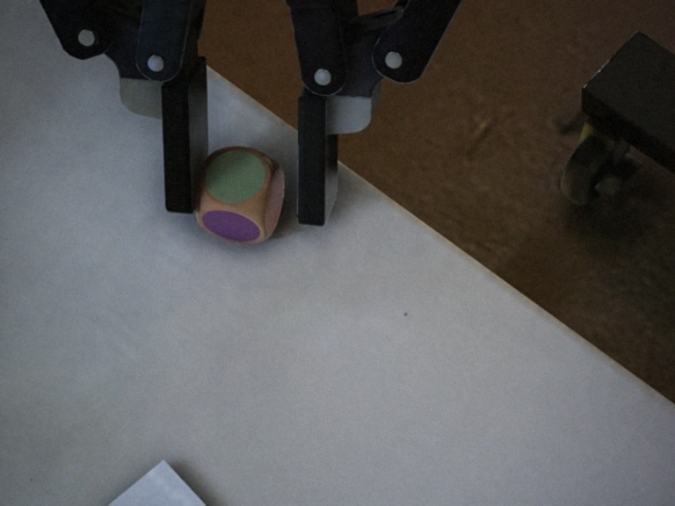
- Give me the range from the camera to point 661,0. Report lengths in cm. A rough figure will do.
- The camera is 200 centimeters from point 661,0.
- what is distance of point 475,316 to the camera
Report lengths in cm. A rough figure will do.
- I'd estimate 66 centimeters.
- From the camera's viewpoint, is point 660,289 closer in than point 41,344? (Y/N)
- N
